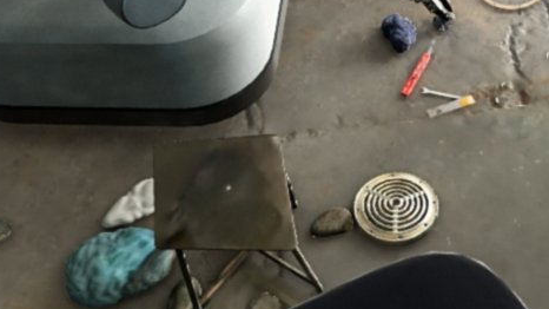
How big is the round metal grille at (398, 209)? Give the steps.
Real size ≈ 14.6 cm
Edges: (353, 209), (438, 209)
Size in pixels = 438 - 353 = 85 px
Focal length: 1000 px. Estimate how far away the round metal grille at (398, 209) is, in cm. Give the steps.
Depth = focal length · real size / size in pixels = 1000 · 14.6 / 85 = 171.8 cm
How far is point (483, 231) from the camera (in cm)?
172.0
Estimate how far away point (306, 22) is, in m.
2.02
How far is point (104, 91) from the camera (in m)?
1.74
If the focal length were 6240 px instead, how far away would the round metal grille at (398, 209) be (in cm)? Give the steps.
Depth = focal length · real size / size in pixels = 6240 · 14.6 / 85 = 1071.8 cm
